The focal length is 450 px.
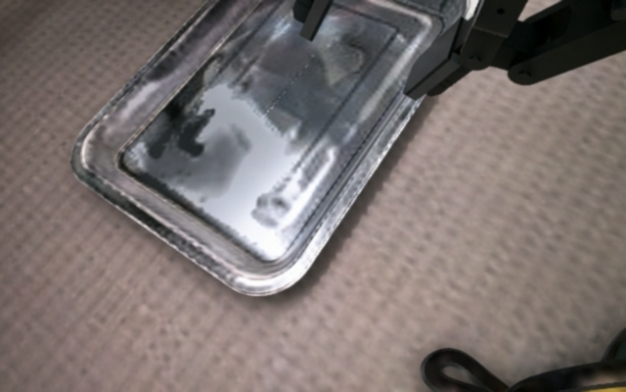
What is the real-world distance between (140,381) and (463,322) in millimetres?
167

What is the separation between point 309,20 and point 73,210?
198 millimetres

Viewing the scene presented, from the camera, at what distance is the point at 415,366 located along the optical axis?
8.62 inches

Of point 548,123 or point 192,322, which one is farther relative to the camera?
point 548,123

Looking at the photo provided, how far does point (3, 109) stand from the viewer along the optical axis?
1.104ft

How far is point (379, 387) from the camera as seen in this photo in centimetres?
21.7

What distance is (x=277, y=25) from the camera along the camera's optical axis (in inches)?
13.07

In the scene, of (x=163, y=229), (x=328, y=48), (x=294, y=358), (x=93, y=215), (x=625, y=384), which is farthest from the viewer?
(x=328, y=48)

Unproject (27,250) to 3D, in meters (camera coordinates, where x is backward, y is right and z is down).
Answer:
(-0.280, -0.176, 0.034)

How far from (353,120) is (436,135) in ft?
0.170

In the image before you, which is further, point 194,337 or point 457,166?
point 457,166

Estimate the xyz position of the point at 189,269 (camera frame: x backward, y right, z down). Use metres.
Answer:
(-0.258, -0.071, 0.042)

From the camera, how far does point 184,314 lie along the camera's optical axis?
24.7cm

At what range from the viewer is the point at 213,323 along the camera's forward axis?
0.242 m

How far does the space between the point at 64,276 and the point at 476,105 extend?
10.58 inches

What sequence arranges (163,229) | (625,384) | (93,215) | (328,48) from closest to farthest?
(625,384)
(163,229)
(93,215)
(328,48)

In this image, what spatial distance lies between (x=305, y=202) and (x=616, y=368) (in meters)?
0.166

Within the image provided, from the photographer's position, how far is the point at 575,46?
15.1cm

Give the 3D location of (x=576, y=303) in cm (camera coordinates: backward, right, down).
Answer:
(-22.1, 12.8, 5.2)

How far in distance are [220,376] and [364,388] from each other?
0.073 meters

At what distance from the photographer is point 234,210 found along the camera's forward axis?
0.885 feet

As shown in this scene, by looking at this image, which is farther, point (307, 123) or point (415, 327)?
point (307, 123)

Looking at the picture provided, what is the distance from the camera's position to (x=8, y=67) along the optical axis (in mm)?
356
